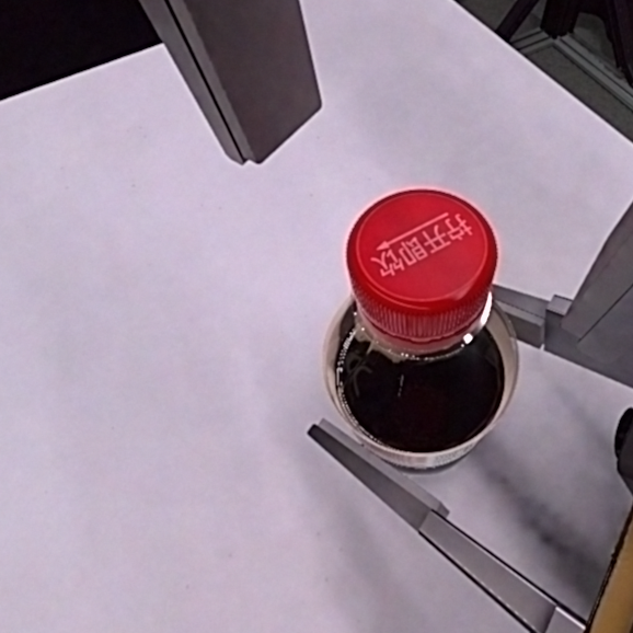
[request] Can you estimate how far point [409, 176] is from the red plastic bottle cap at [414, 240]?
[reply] 23.4 cm
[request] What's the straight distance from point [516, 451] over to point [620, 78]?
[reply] 149.7 cm
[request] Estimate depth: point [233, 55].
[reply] 5.7 cm
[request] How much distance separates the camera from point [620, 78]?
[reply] 111.2 cm
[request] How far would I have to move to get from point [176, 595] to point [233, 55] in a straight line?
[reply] 23.0 cm
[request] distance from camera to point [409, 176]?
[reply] 28.8 cm
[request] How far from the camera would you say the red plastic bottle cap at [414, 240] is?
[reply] 7.6 cm
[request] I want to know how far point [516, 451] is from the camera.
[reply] 19.9 cm
